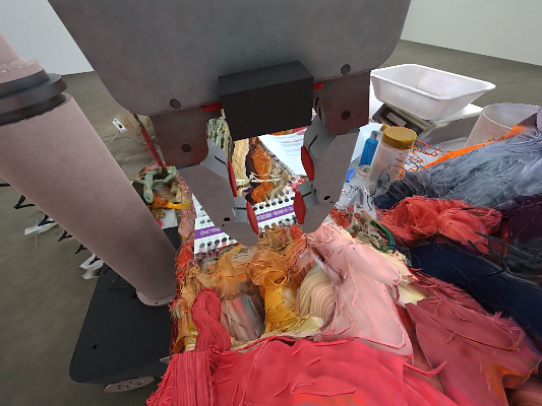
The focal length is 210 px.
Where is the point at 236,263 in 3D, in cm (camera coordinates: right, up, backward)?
(-5.3, -9.2, -31.8)

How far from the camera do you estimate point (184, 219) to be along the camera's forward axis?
47.0 centimetres

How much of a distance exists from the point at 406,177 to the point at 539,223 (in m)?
0.20

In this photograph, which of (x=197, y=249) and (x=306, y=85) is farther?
(x=197, y=249)

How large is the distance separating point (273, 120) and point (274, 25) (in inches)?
1.52

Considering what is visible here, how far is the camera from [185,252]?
397 mm

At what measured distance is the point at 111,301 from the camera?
2.286 ft

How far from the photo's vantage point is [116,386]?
64.0 centimetres

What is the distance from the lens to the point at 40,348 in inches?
32.71

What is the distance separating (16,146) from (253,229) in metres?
0.37

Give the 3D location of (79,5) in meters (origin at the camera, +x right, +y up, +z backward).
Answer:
(-0.070, 0.072, -0.076)

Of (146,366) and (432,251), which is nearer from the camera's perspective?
(432,251)

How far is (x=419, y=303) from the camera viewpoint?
0.624 feet

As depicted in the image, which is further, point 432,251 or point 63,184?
point 63,184

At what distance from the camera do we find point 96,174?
386 mm

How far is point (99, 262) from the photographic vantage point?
42.85 inches

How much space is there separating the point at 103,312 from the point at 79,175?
55.2 centimetres
